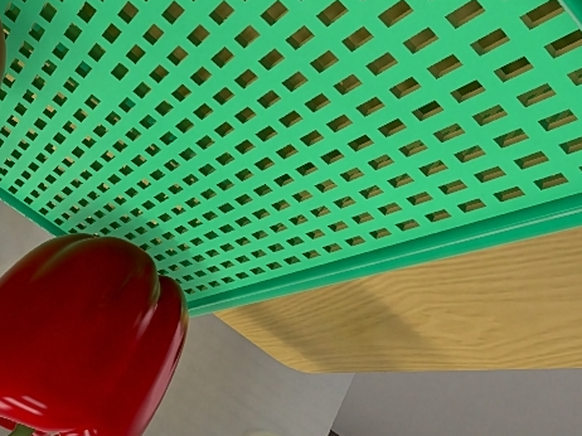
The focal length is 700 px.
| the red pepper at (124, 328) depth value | 10 inches |
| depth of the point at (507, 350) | 17 inches |
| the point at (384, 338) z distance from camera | 20 inches |
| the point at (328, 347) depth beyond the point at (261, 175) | 15 inches |
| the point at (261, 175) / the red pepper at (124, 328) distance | 3 inches |
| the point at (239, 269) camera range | 10 inches |
